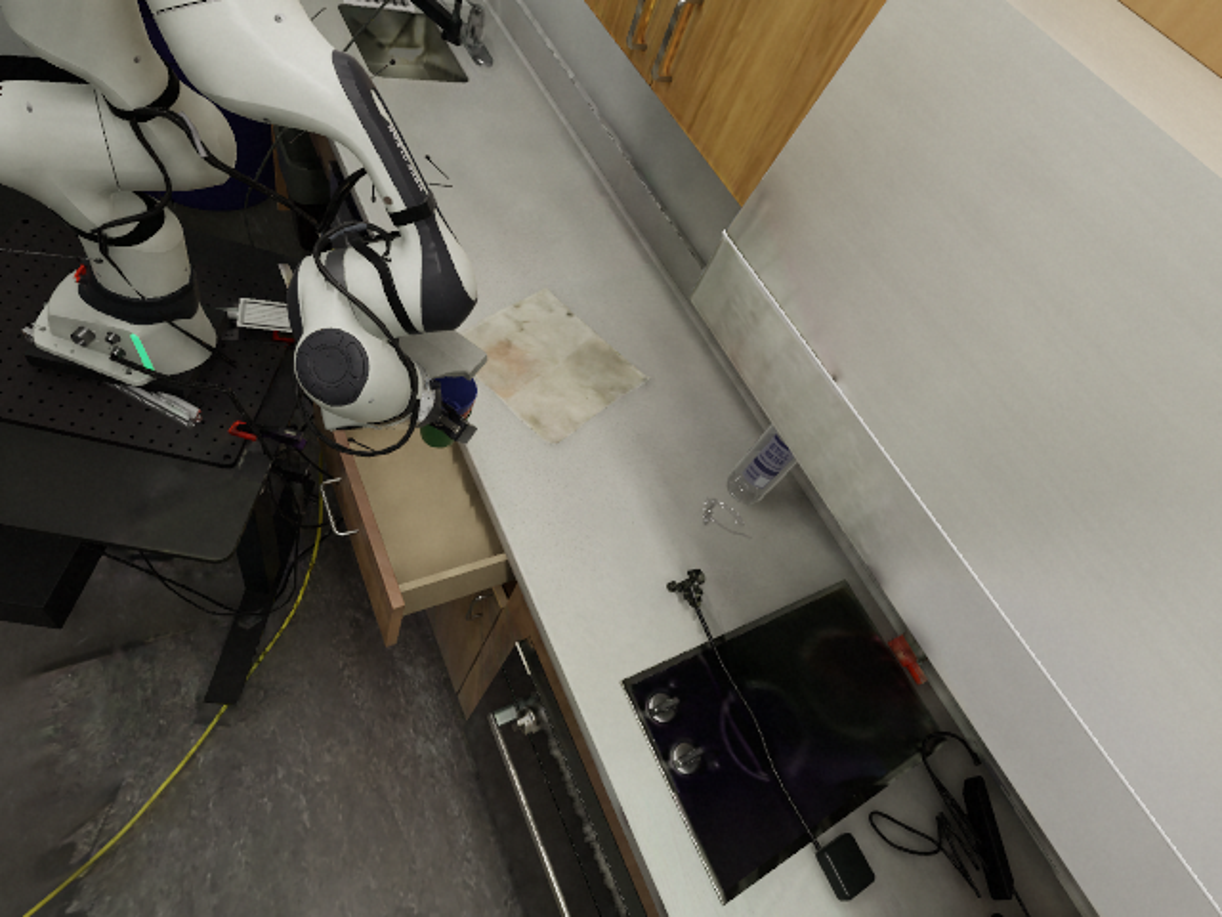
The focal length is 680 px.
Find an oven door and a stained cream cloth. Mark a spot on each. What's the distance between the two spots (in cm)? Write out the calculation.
Oven door: pixel (512, 805), depth ≈ 134.6 cm
Stained cream cloth: pixel (526, 354), depth ≈ 129.0 cm
Gap across the image ≈ 88.8 cm
Depth gap = 134.6 - 129.0 = 5.6 cm
Total distance = sqrt(gap across the image^2 + depth gap^2) = sqrt(88.8^2 + 5.6^2) = 89.0 cm
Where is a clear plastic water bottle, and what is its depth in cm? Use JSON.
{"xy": [741, 478], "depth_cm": 121.7}
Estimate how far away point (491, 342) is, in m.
1.278
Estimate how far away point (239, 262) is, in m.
1.225
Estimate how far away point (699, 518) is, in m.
1.210
